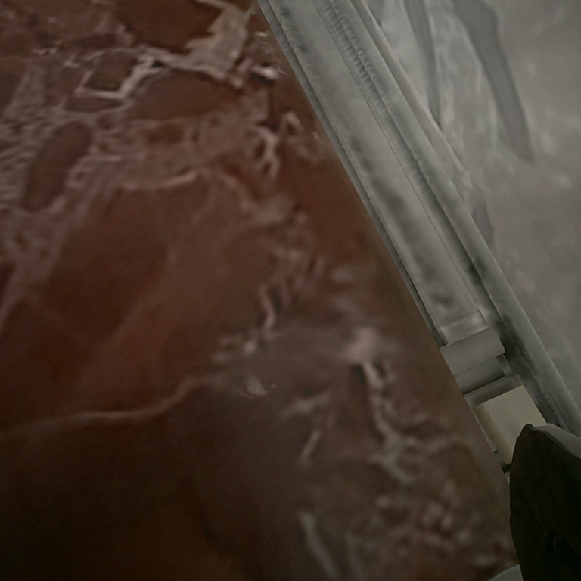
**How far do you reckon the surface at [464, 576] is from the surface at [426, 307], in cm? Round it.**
The distance is about 11 cm.

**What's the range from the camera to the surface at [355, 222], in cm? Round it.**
It's about 23 cm away.

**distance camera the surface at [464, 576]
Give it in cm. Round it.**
Close to 20 cm.

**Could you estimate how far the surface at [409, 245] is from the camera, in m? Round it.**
Around 0.28 m.

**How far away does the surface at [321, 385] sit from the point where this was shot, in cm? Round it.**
Depth: 21 cm.

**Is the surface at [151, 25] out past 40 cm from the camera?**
Nope

